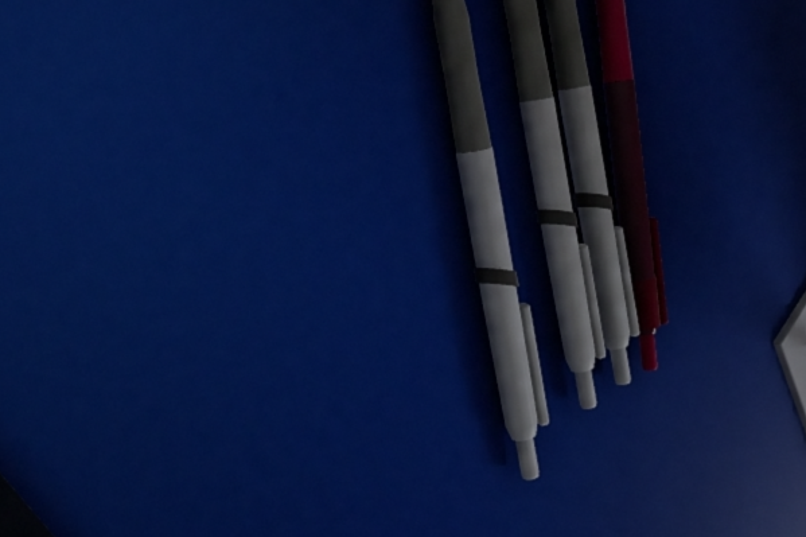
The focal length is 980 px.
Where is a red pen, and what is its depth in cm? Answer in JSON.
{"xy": [630, 213], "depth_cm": 31.6}
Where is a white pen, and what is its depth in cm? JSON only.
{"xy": [610, 259], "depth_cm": 30.5}
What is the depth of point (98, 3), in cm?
20.0
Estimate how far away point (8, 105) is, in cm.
18.7
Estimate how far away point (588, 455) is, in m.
0.31
